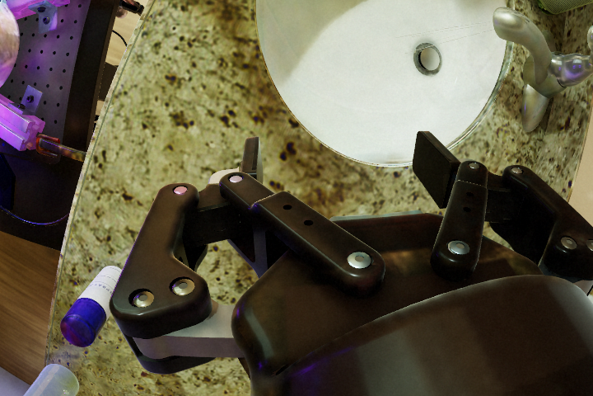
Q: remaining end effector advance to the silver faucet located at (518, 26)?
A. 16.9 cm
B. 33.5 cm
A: A
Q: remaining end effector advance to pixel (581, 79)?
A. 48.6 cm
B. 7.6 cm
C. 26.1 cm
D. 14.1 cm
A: D
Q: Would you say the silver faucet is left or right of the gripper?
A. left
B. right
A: B
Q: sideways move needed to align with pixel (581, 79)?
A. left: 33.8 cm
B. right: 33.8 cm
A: B
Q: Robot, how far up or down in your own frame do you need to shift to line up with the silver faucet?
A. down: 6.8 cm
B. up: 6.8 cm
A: B
